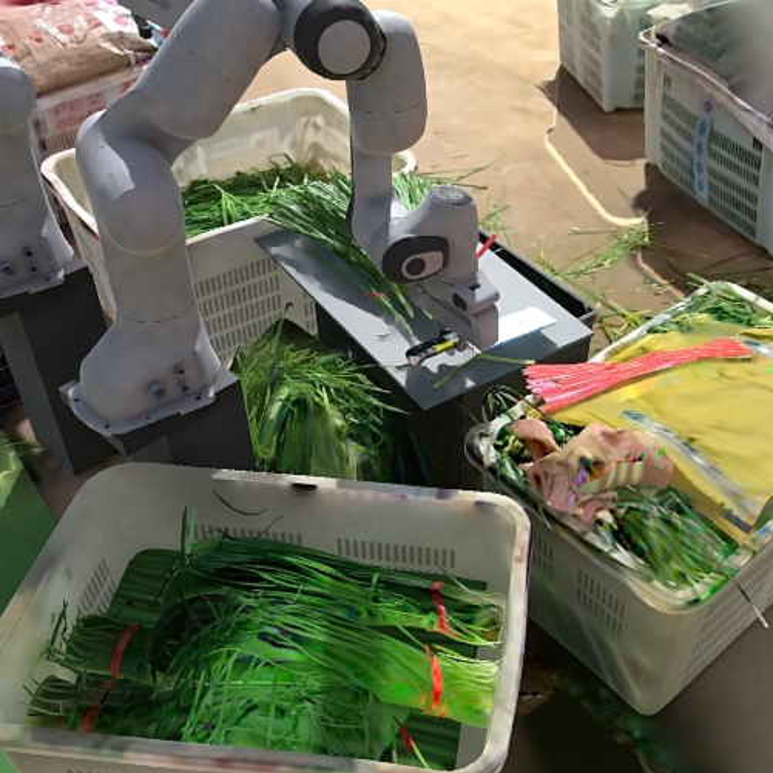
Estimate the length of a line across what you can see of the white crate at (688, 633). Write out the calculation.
Real size: about 52.0 cm
Edge pixels: (466, 455), (706, 665)
Apparent size = sqrt((706 - 466)^2 + (665 - 455)^2) = 319 px
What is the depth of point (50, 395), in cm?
189.6
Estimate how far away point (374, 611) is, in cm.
152.2
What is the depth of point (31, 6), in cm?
248.6
